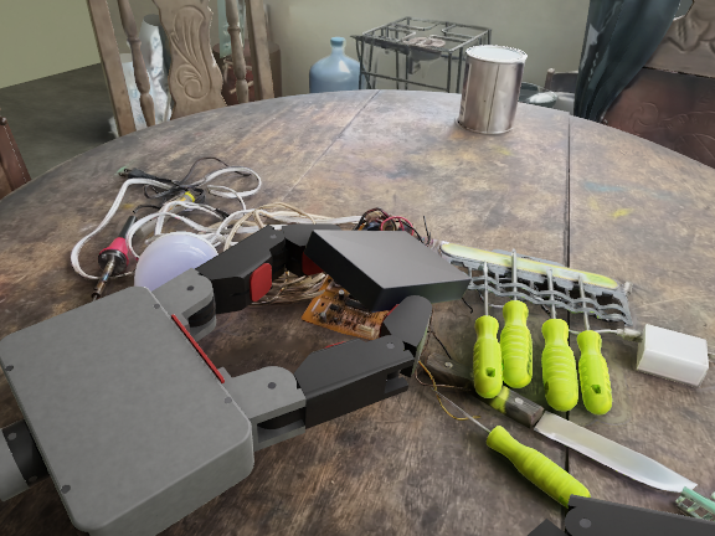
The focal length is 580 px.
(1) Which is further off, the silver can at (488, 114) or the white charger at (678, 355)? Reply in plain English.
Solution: the silver can
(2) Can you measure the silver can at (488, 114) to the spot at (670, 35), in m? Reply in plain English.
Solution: Around 0.425 metres, point to point.
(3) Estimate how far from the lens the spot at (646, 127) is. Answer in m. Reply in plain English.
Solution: 1.202 metres.
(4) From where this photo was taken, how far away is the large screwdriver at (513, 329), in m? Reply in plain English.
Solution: 0.540 metres from the camera.
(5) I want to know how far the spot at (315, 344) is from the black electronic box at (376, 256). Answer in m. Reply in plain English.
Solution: approx 0.117 metres
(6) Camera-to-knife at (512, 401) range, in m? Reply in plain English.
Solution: It's 0.493 metres away.
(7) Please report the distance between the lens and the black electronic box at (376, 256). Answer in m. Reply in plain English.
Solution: Roughly 0.510 metres.
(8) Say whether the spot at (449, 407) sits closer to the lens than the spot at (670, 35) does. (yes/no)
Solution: Yes.
